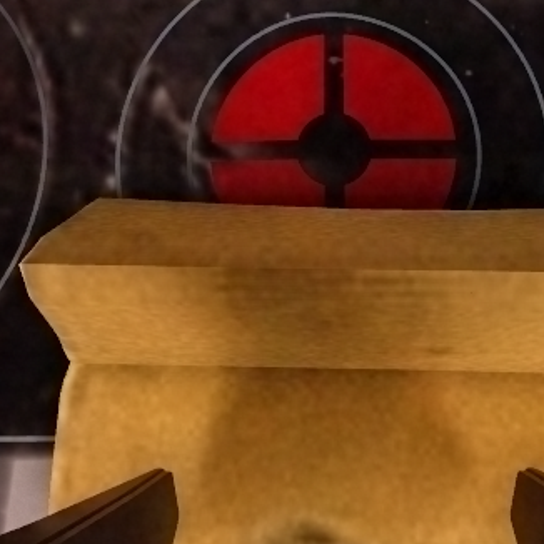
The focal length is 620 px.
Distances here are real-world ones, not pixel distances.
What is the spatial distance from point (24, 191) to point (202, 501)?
7.2 centimetres

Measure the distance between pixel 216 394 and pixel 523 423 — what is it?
58 millimetres

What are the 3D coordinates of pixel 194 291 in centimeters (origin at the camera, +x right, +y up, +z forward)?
(-1.2, -0.2, 9.7)

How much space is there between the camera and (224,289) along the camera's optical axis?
9.7 cm

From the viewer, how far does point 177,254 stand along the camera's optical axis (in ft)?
0.32

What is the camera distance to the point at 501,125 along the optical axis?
0.12 m

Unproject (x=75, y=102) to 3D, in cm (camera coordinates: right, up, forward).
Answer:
(-4.2, 3.7, 13.4)

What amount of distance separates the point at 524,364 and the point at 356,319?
0.04 metres

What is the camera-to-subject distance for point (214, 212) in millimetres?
116

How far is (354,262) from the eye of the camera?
9.3 cm

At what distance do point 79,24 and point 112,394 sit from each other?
0.08 m

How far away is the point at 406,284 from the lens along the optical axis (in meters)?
0.09

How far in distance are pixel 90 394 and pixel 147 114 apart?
57 mm

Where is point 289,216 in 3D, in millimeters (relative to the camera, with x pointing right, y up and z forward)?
(3, 11, 113)

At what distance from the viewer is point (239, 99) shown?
0.425 ft

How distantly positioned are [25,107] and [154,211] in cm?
4.3

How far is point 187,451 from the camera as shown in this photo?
0.12 m

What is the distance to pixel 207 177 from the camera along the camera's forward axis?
13.1cm
